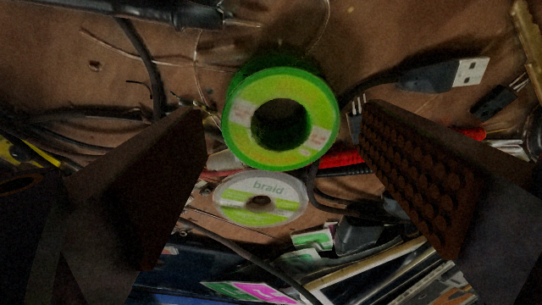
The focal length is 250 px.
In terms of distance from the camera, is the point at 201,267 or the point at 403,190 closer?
the point at 403,190

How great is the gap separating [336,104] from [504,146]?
10.6cm

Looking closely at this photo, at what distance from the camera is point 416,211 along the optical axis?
0.058 meters

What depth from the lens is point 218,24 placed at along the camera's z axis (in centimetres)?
8.8

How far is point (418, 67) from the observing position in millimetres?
103

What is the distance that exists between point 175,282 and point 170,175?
0.187 m

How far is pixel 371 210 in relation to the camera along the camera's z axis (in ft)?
0.530

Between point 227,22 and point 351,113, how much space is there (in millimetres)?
67

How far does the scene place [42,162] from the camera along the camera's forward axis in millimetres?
118

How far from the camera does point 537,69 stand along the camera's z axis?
0.105m

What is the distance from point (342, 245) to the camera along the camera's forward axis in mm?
161

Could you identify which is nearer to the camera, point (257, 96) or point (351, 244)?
point (257, 96)

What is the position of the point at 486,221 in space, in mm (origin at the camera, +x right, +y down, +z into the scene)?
(36, 12, 42)

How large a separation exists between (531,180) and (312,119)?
6.8cm

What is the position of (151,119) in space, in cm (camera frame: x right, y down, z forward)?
(-5.6, -1.6, 11.7)

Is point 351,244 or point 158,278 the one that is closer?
point 351,244

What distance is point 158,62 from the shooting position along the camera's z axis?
10.3cm
